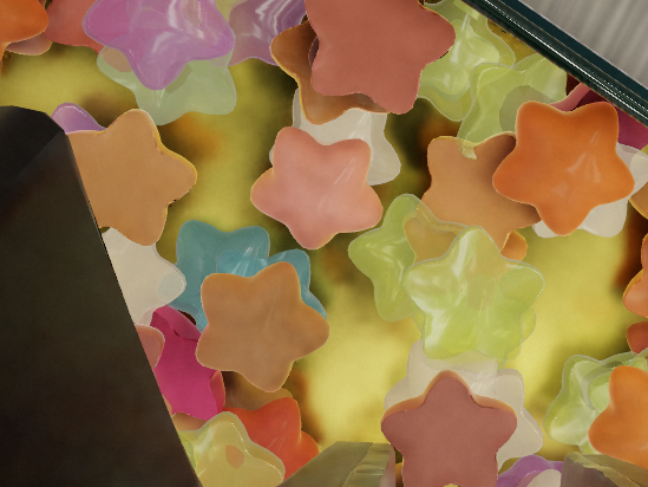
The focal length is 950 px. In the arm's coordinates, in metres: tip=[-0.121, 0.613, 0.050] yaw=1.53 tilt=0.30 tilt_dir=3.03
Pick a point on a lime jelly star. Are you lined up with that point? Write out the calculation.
Lime jelly star: at (479, 315)
Going straight down, the gripper lands at: (465, 355)
Offset right in the picture ≈ 0.002 m
Offset up in the picture ≈ 0.011 m
Picture right, in the arm's axes = (cos(yaw), sin(yaw)) = (cos(1.53), sin(1.53)) = (0.041, 0.999)
Picture up, in the arm's axes = (-sin(yaw), cos(yaw)) = (-0.999, 0.041)
Move = offset right * picture right + offset up * picture up = 0.002 * (0.041, 0.999) + 0.011 * (-0.999, 0.041) = (-0.011, 0.002) m
New position = tip + move = (-0.121, 0.613) + (-0.011, 0.002) = (-0.132, 0.615) m
Distance to move = sqrt((-0.011)^2 + 0.002^2) = 0.011 m
Lined up (within 0.02 m)? 0.011 < 0.02, so yes
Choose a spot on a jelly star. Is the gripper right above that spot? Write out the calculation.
Jelly star: at (447, 434)
Going straight down, the gripper lands at: (465, 355)
Offset right in the picture ≈ -0.003 m
Offset up in the picture ≈ -0.008 m
Picture right, in the arm's axes = (cos(yaw), sin(yaw)) = (cos(1.53), sin(1.53)) = (0.041, 0.999)
Picture up, in the arm's axes = (-sin(yaw), cos(yaw)) = (-0.999, 0.041)
Move = offset right * picture right + offset up * picture up = -0.003 * (0.041, 0.999) + (-0.008) * (-0.999, 0.041) = (0.008, -0.003) m
New position = tip + move = (-0.121, 0.613) + (0.008, -0.003) = (-0.113, 0.610) m
Distance to move = sqrt(0.008^2 + (-0.003)^2) = 0.009 m
Lined up (within 0.02 m)? 0.009 < 0.02, so yes
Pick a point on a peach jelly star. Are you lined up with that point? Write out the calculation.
Peach jelly star: at (269, 304)
Going straight down, the gripper lands at: (465, 355)
Offset right in the picture ≈ -0.029 m
Offset up in the picture ≈ 0.013 m
Picture right, in the arm's axes = (cos(yaw), sin(yaw)) = (cos(1.53), sin(1.53)) = (0.041, 0.999)
Picture up, in the arm's axes = (-sin(yaw), cos(yaw)) = (-0.999, 0.041)
Move = offset right * picture right + offset up * picture up = -0.029 * (0.041, 0.999) + 0.013 * (-0.999, 0.041) = (-0.014, -0.028) m
New position = tip + move = (-0.121, 0.613) + (-0.014, -0.028) = (-0.135, 0.585) m
Distance to move = sqrt((-0.014)^2 + (-0.028)^2) = 0.031 m
Lined up (within 0.02 m)? 0.031 >= 0.02, so no
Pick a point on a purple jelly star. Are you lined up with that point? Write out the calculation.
Purple jelly star: at (187, 25)
Going straight down, the gripper lands at: (465, 355)
Offset right in the picture ≈ -0.038 m
Offset up in the picture ≈ 0.052 m
Picture right, in the arm's axes = (cos(yaw), sin(yaw)) = (cos(1.53), sin(1.53)) = (0.041, 0.999)
Picture up, in the arm's axes = (-sin(yaw), cos(yaw)) = (-0.999, 0.041)
Move = offset right * picture right + offset up * picture up = -0.038 * (0.041, 0.999) + 0.052 * (-0.999, 0.041) = (-0.054, -0.036) m
New position = tip + move = (-0.121, 0.613) + (-0.054, -0.036) = (-0.175, 0.577) m
Distance to move = sqrt((-0.054)^2 + (-0.036)^2) = 0.065 m
Lined up (within 0.02 m)? 0.065 >= 0.02, so no
